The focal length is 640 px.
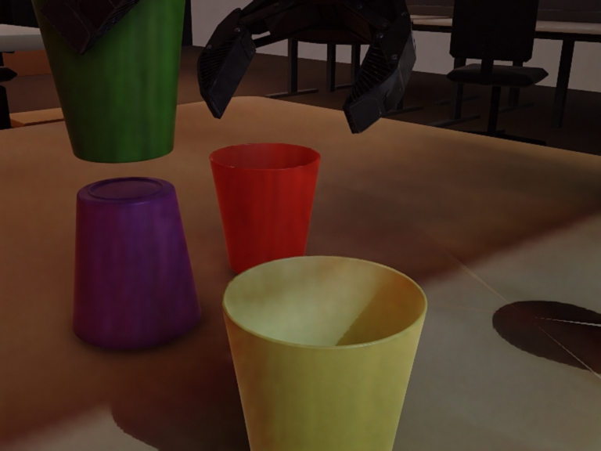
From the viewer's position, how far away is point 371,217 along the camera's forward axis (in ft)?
1.85

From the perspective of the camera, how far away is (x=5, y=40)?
1151 mm

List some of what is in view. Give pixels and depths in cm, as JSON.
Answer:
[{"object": "purple plastic cup", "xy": [144, 283], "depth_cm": 34.8}, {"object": "yellow plastic cup", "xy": [297, 317], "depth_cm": 27.6}, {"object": "red plastic cup", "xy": [271, 187], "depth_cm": 40.8}]

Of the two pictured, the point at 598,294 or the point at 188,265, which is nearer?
the point at 188,265

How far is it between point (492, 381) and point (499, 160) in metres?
0.47

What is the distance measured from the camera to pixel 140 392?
1.041 feet

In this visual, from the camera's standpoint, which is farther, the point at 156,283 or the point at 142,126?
the point at 156,283

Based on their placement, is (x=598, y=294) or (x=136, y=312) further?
(x=598, y=294)

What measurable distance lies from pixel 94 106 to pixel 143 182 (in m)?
0.07

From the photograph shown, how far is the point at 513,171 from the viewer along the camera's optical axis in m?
0.71

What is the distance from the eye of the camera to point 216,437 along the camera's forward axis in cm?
28.6

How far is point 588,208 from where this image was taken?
59.1cm

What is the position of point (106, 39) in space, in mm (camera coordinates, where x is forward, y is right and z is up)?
(301, -91, 87)

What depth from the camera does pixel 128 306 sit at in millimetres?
348

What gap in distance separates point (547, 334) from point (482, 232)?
0.553 feet

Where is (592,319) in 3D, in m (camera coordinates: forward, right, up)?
(0.392, 0.177, -0.057)

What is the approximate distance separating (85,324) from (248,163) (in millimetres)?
172

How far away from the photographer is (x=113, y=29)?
300 mm
